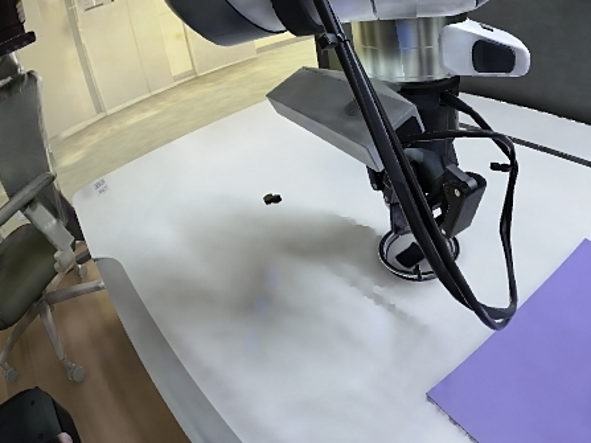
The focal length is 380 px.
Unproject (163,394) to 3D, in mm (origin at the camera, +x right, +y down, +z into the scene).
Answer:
(-124, 158, 308)

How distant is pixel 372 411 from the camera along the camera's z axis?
25.7 centimetres

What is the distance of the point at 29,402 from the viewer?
19.5cm

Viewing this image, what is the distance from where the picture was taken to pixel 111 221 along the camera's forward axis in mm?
558

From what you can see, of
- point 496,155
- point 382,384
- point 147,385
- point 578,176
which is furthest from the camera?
point 147,385

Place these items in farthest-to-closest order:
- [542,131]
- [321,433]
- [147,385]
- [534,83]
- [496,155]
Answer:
[147,385] → [534,83] → [542,131] → [496,155] → [321,433]

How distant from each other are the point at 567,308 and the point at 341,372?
21.3 cm

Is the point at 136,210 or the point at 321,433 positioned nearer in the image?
the point at 321,433

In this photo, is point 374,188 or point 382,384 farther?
point 374,188

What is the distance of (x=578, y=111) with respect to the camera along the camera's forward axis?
0.55 m

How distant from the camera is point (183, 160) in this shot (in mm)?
688

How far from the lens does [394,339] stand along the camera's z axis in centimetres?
30.5

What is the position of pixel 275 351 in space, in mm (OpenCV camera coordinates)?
(-19, 114, 321)

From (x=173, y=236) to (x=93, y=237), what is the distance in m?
0.16

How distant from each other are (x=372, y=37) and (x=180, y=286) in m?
0.32

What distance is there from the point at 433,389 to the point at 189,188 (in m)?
0.47

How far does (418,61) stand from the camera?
22.0cm

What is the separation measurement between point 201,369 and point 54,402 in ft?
0.45

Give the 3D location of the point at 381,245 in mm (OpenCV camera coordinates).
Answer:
(89, 25, 386)

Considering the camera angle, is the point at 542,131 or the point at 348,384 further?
the point at 542,131

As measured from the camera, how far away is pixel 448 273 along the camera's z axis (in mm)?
125

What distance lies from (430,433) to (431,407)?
0.069 feet

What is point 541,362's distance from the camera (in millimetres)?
243
